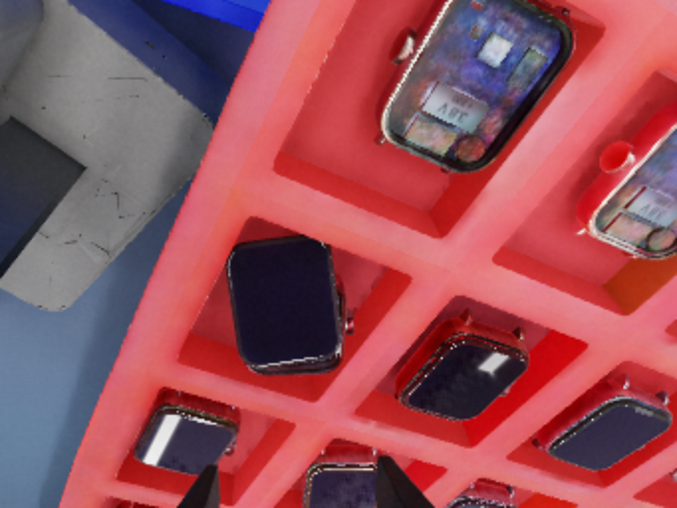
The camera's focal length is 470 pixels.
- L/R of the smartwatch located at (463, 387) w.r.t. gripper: right
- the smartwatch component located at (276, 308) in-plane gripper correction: left 0.6 centimeters / up 3.1 centimeters
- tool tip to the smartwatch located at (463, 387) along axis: 4.8 centimeters
